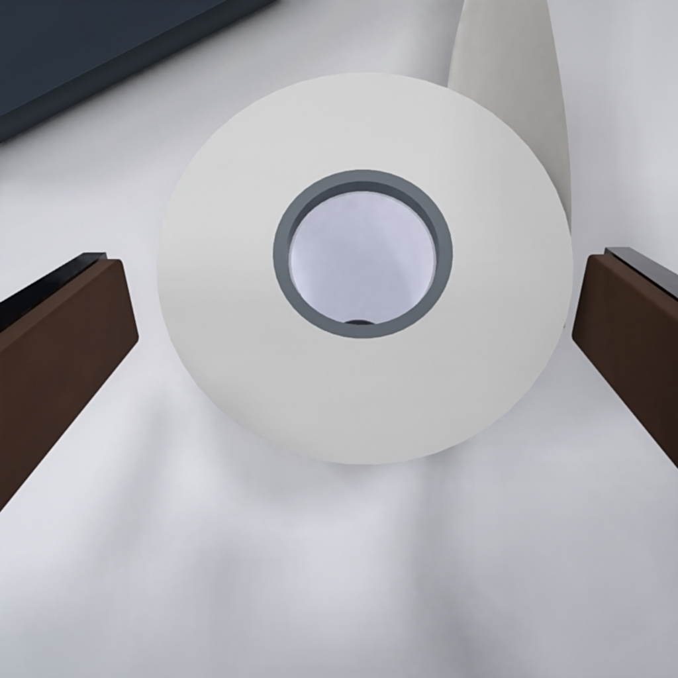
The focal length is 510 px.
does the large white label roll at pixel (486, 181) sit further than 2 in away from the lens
yep
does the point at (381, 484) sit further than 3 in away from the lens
yep
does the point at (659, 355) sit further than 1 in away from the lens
yep
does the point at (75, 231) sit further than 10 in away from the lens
nope
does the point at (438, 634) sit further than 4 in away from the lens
yep
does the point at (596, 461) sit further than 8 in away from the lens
nope
